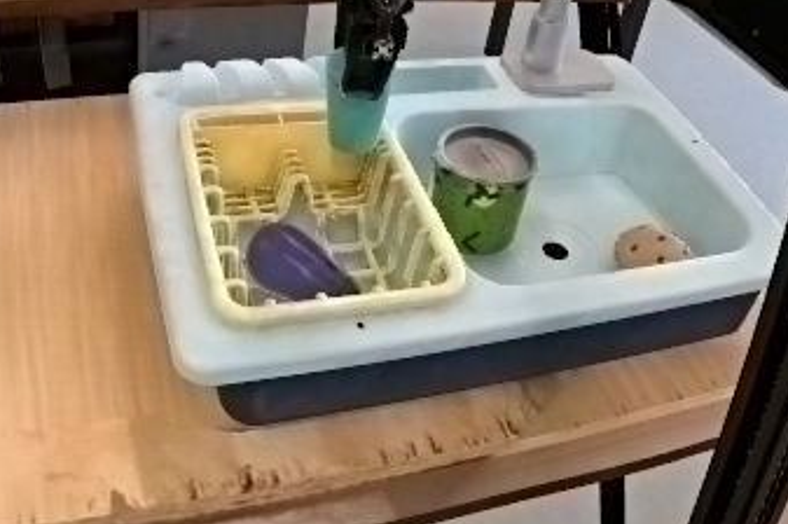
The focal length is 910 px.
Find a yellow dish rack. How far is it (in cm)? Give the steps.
Pixel: (302, 155)
Edge pixels: (192, 221), (423, 192)
Span in the image = sqrt((423 - 192)^2 + (221 - 192)^2) = 233 px
Physical span ≈ 13.2 cm
Distance from the camera = focal length * physical span / span in the image = 910 * 13.2 / 233 = 51.6 cm
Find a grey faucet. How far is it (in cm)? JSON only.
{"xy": [543, 61], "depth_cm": 65.4}
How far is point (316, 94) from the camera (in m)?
0.591
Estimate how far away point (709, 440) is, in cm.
54.5
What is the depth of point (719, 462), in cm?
24.9
